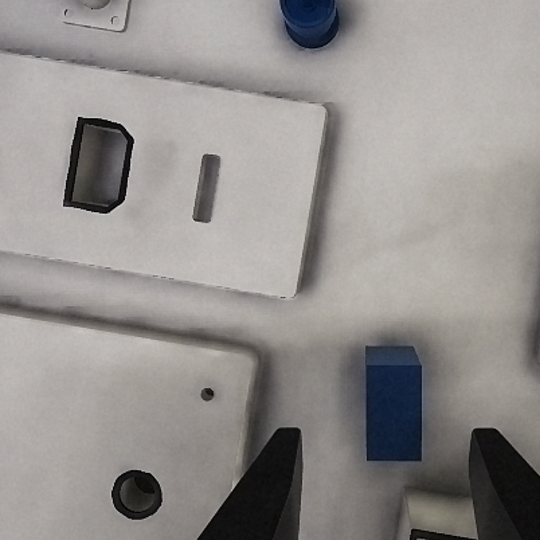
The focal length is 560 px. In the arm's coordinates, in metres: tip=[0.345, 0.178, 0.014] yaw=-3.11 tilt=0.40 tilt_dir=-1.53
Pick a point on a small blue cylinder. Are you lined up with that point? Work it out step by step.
Small blue cylinder: at (310, 11)
Where the gripper would land: (380, 408)
Offset right in the picture ≈ -0.017 m
Offset up in the picture ≈ 0.091 m
Picture right, in the arm's axes = (cos(yaw), sin(yaw)) = (cos(-3.11), sin(-3.11)) = (-1.000, -0.032)
Picture up, in the arm's axes = (-sin(yaw), cos(yaw)) = (0.032, -1.000)
Move = offset right × picture right + offset up × picture up = -0.017 × (-1.000, -0.032) + 0.091 × (0.032, -1.000) = (0.020, -0.090) m
Goal = tip + move = (0.345, 0.178) + (0.020, -0.090) = (0.365, 0.088) m
Length of the move = √(0.020² + (-0.090)²) = 0.092 m
Lined up (within 0.02 m)? 0.092 ≥ 0.02, so no
